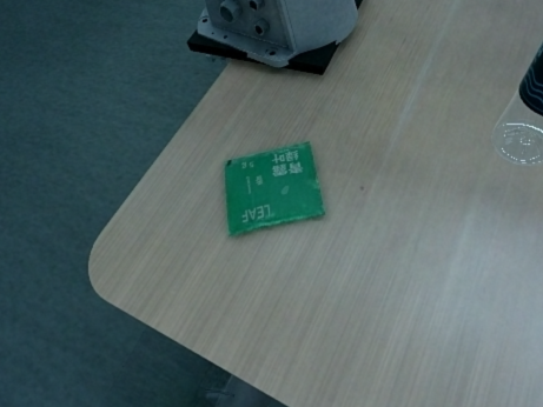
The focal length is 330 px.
depth of the green tea packet at (267, 199):
34.5 cm
Euclidean distance the surface at (173, 355) to the green tea packet at (267, 199):
83.6 cm
the surface at (79, 169) depth from viewpoint:
144.0 cm
the surface at (528, 178) depth value:
30.5 cm
the surface at (424, 121) camera depth:
36.2 cm
the surface at (346, 405) observed depth:
24.5 cm
